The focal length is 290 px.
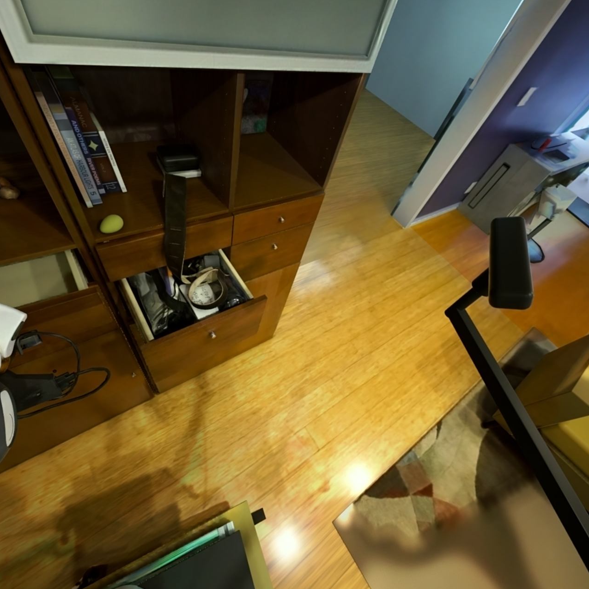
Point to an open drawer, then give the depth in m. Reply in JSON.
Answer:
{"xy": [183, 351], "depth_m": 0.802}

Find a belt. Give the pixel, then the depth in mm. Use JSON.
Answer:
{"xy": [177, 184], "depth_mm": 755}

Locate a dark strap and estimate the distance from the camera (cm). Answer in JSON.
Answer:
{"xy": [160, 283], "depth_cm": 80.5}

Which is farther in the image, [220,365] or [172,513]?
[220,365]

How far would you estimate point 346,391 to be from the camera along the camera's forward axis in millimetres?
1759

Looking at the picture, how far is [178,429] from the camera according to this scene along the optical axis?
1442 millimetres

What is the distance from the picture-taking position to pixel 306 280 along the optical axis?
2199mm

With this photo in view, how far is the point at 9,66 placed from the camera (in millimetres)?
402

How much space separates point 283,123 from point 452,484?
194.3 centimetres

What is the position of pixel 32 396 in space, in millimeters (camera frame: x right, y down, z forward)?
(-410, 160, 457)

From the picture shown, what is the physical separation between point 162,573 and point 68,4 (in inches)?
38.94

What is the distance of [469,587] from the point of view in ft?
4.384

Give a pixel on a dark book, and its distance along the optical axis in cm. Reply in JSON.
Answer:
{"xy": [66, 88], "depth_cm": 56.8}

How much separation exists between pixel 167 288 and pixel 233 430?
98.1 centimetres

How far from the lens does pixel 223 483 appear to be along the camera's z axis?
135.8 centimetres

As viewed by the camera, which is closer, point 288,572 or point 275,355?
point 288,572

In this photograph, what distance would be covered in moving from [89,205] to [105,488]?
1219 mm

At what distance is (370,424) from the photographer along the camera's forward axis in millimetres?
1677

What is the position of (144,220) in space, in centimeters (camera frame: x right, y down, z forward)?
(-37.8, -18.8, 73.9)

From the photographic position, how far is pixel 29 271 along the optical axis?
27.40 inches

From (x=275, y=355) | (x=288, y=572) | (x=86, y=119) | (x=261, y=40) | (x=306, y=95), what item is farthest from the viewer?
(x=275, y=355)

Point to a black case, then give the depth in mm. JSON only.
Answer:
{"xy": [187, 161], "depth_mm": 835}
